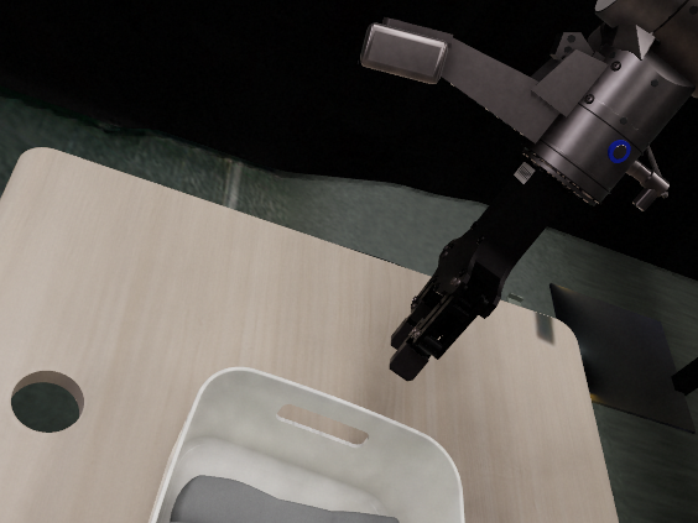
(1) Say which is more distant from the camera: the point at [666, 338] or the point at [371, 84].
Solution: point at [666, 338]
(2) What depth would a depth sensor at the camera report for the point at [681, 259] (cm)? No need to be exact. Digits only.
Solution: 225
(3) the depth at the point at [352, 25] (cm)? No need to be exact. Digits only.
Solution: 151
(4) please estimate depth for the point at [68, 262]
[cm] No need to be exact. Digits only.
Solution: 65
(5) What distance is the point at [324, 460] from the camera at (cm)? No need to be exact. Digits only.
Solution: 61
